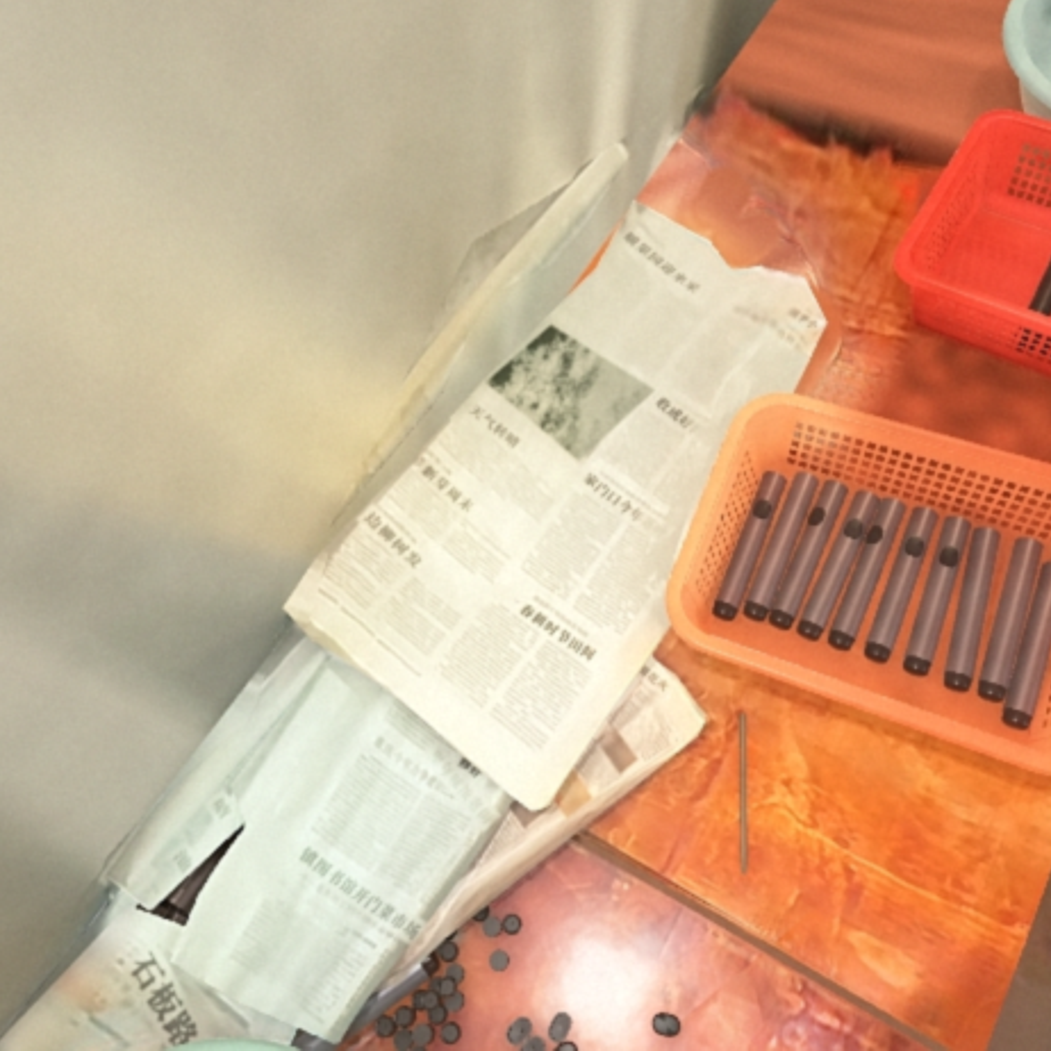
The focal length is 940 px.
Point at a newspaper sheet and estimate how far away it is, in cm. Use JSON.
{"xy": [340, 806], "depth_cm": 72.2}
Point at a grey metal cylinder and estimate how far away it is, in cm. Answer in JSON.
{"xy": [1045, 622], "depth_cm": 76.0}
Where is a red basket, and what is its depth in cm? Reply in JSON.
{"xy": [986, 276], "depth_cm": 96.9}
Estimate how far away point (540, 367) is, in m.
0.85
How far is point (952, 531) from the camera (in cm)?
80.3
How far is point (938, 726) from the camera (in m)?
0.67
